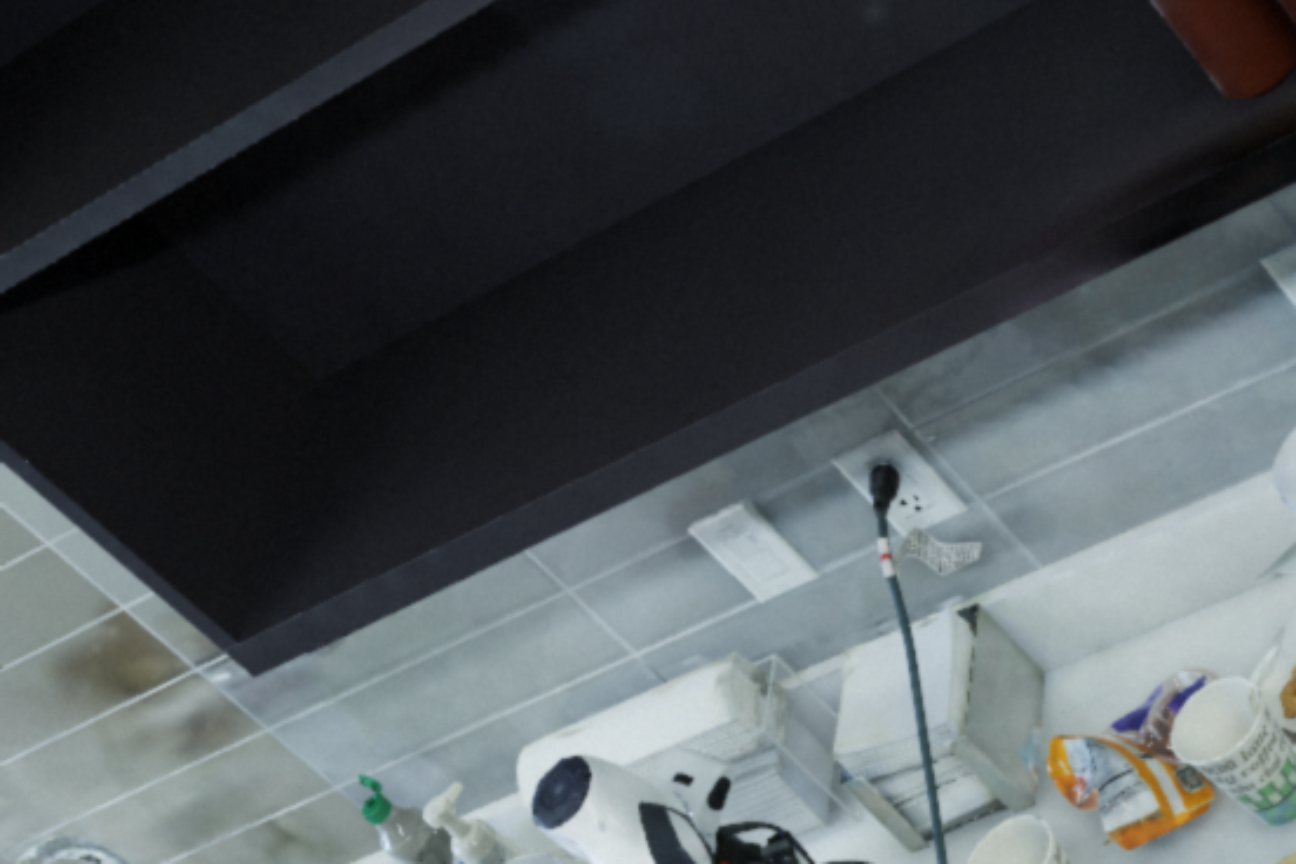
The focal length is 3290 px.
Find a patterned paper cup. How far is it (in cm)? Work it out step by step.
Pixel: (1229, 759)
Edge pixels: (1216, 786), (1279, 723)
Span in the image = sqrt((1279 - 1216)**2 + (786 - 723)**2) = 89 px
Actual span ~ 7.3 cm
Distance = focal length * actual span / span in the image = 3290 * 7.3 / 89 = 269.9 cm
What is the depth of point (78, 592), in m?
3.184
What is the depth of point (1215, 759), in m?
2.680
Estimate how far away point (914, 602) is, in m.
3.060
